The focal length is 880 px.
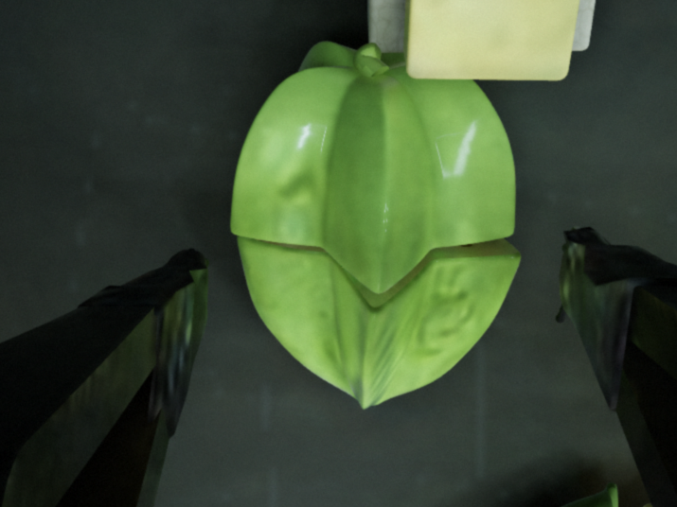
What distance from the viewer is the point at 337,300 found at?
6.41 inches

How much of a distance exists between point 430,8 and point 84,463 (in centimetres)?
8.0

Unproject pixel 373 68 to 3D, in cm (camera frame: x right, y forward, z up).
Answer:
(0.6, 14.4, 3.0)

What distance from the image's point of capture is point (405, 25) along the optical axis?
0.456ft

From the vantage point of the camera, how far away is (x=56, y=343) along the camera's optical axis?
0.110 m

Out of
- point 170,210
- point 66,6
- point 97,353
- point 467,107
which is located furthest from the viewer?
point 170,210

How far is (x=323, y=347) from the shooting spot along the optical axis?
17.7 cm

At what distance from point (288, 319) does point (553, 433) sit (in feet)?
0.290

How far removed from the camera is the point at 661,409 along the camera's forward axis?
0.419 feet

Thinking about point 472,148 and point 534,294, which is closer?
point 472,148

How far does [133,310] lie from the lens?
4.88 inches

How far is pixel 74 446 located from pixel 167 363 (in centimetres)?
3.6

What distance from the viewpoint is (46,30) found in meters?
0.168

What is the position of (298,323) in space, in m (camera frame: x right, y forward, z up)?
(-0.008, 0.172, -0.014)

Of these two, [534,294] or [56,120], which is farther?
[534,294]

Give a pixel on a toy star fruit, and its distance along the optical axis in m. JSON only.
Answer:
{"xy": [376, 136], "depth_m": 0.135}

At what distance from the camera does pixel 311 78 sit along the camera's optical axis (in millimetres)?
142

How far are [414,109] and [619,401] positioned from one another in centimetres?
5.6
